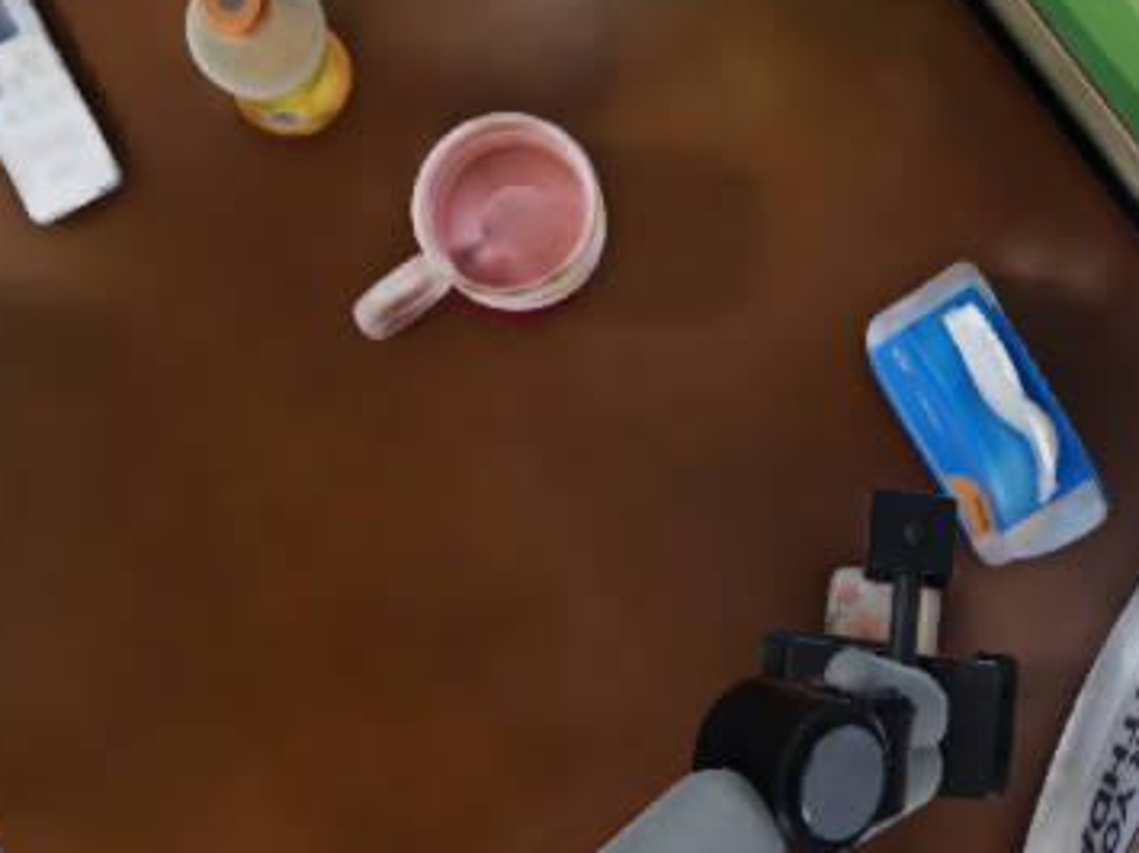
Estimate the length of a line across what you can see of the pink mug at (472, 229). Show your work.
Physical span ~ 9.0 cm
Opposite edges: (452, 128), (487, 304)
Apparent span = sqrt((487 - 452)**2 + (304 - 128)**2) = 179 px
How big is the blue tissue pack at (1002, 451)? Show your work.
Physical span ~ 14.7 cm
Opposite edges: (911, 294), (1058, 548)
Apparent span = sqrt((1058 - 911)**2 + (548 - 294)**2) = 293 px
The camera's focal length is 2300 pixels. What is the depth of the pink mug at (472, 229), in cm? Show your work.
Distance from the camera = focal length * physical span / apparent span = 2300 * 9.0 / 179 = 115.6 cm
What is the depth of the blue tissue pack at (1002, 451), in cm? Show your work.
Distance from the camera = focal length * physical span / apparent span = 2300 * 14.7 / 293 = 115.4 cm
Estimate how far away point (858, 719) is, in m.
0.935
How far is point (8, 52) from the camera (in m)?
1.252
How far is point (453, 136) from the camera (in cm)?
116.1
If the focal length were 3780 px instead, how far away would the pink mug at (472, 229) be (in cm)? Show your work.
Distance from the camera = focal length * physical span / apparent span = 3780 * 9.0 / 179 = 190.1 cm
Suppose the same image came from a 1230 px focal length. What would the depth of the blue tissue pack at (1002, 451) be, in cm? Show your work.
Distance from the camera = focal length * physical span / apparent span = 1230 * 14.7 / 293 = 61.7 cm
